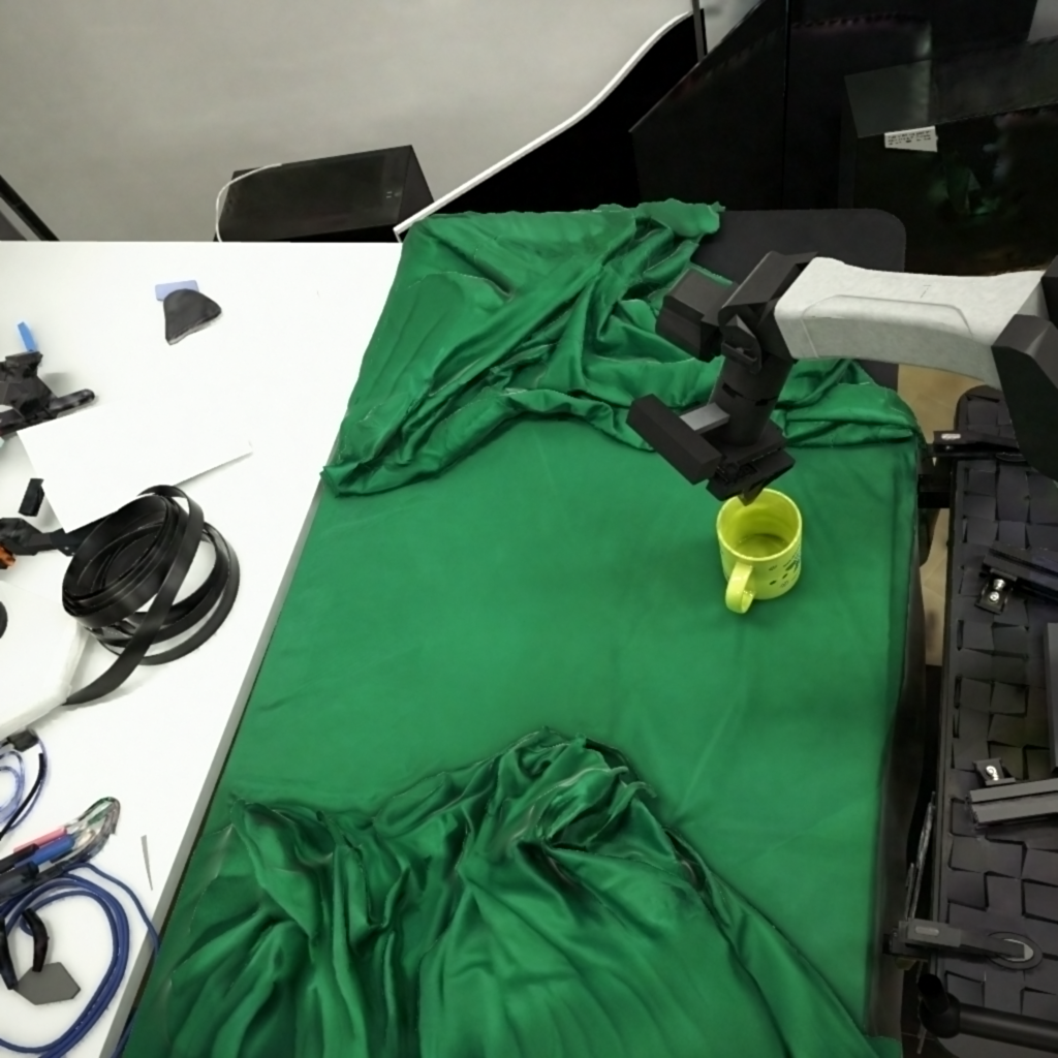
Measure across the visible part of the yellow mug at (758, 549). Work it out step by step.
True size ≈ 8.1 cm
Opposite edges: (721, 554), (800, 544)
Apparent size = √((800 − 721)² + (554 − 544)²) = 80 px
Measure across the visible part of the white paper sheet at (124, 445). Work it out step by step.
True size ≈ 27.1 cm
Opposite edges: (43, 481), (225, 401)
Apparent size = √((225 − 43)² + (481 − 401)²) = 199 px
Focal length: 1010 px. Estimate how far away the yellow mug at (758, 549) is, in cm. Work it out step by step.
Distance from the camera = focal length × true size ÷ apparent size = 1010 × 8.1 ÷ 80 = 102.3 cm
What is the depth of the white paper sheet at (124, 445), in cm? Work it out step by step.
Distance from the camera = focal length × true size ÷ apparent size = 1010 × 27.1 ÷ 199 = 137.5 cm
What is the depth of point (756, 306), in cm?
77.7
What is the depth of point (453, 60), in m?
2.065
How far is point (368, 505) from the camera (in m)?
1.281
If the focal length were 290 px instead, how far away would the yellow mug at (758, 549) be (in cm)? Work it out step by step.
Distance from the camera = focal length × true size ÷ apparent size = 290 × 8.1 ÷ 80 = 29.4 cm
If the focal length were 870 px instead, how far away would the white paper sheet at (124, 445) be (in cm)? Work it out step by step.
Distance from the camera = focal length × true size ÷ apparent size = 870 × 27.1 ÷ 199 = 118.5 cm
